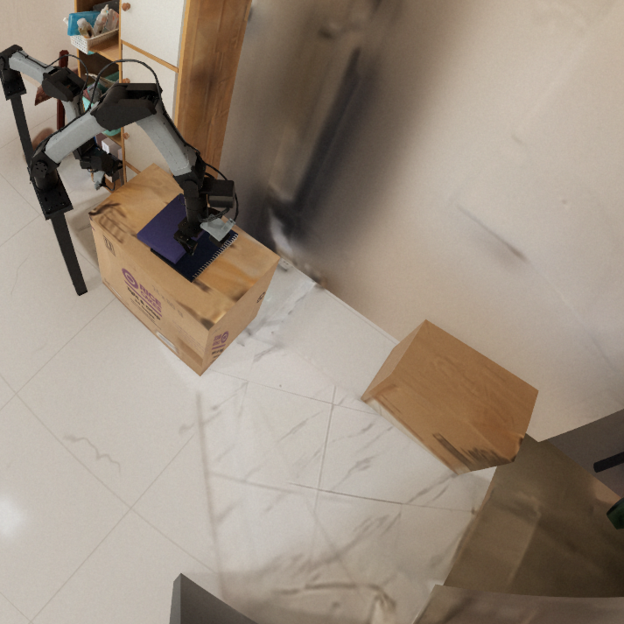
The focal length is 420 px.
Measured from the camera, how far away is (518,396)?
135.1cm

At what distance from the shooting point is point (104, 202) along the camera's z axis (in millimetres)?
1125

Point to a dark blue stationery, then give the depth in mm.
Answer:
[187,269], 1097 mm

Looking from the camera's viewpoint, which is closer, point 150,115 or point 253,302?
point 150,115

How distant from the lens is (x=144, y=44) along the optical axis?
2.951 feet

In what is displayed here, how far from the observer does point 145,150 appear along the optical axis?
1.24 meters

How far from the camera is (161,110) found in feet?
2.46

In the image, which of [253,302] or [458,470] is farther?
[458,470]

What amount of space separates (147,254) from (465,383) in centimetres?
108.9

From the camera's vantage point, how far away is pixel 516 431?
50.19 inches

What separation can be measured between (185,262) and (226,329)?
10.48 inches

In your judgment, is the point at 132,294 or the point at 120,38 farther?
the point at 132,294

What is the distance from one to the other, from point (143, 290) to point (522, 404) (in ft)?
4.30

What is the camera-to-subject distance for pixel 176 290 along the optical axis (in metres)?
1.07

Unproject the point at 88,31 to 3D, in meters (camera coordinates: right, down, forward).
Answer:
(-0.656, -0.819, 0.911)

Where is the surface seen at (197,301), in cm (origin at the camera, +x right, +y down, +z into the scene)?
(-30.3, -2.6, 107.8)

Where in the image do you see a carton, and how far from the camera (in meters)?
(438, 415), 1.313 meters

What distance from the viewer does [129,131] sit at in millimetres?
1218

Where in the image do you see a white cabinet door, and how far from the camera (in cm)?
[154, 8], 79.6 cm

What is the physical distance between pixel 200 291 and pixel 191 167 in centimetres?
35.3
